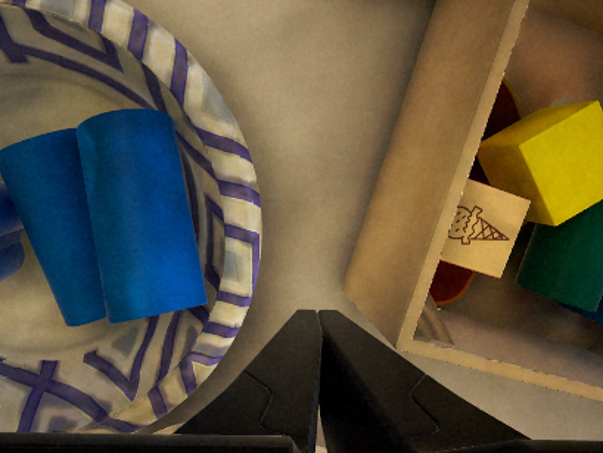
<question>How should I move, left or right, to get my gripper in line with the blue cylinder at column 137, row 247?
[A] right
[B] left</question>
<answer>B</answer>
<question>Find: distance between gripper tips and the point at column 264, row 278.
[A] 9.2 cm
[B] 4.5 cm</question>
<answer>A</answer>
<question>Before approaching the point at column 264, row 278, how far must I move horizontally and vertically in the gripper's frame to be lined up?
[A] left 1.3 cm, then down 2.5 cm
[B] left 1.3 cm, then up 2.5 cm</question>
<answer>A</answer>
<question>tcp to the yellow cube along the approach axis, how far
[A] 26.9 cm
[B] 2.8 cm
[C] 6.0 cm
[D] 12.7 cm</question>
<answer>C</answer>
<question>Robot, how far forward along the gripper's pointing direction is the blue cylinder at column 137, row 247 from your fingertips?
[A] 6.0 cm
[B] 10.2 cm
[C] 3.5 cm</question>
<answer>C</answer>
